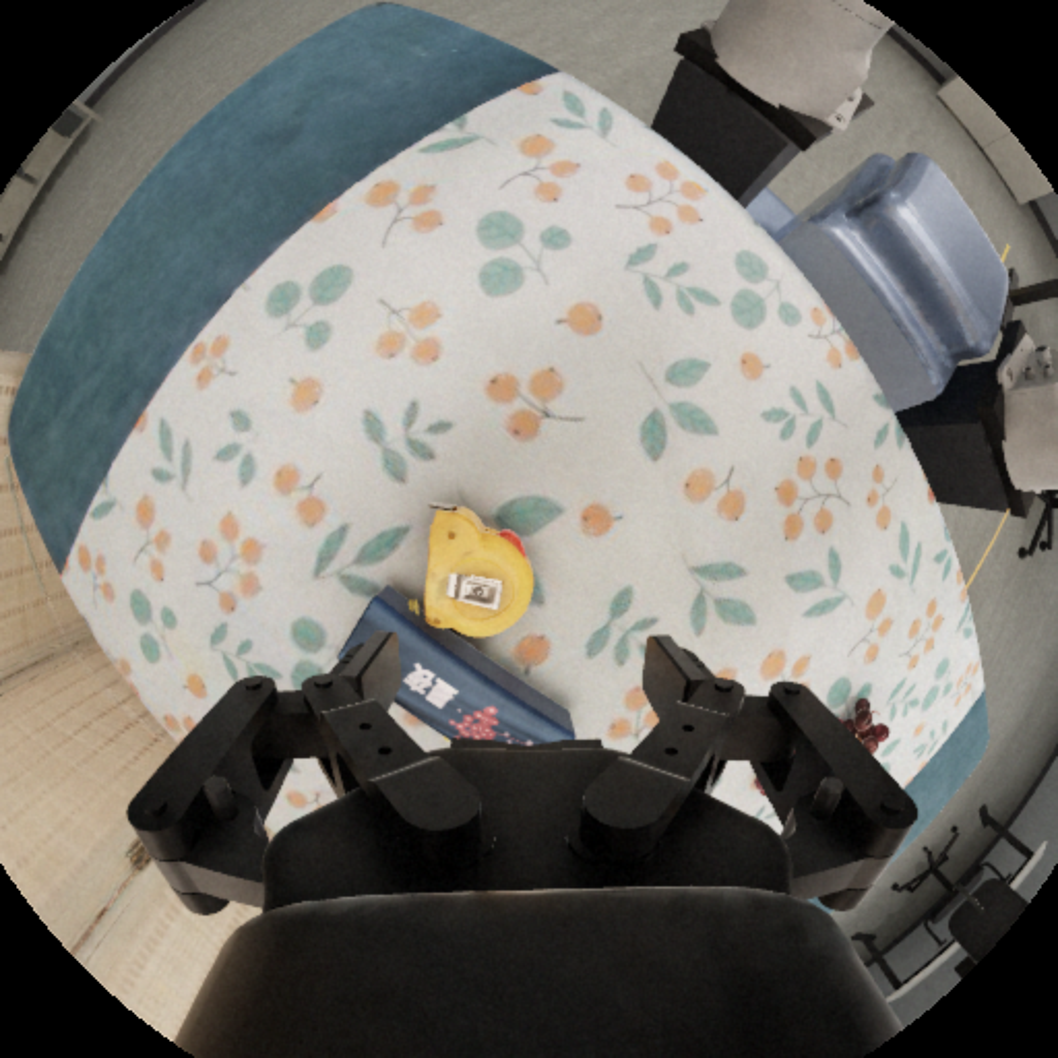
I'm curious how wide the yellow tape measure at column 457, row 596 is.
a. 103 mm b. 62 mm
b.
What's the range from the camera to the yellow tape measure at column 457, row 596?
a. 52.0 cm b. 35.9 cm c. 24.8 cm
c.
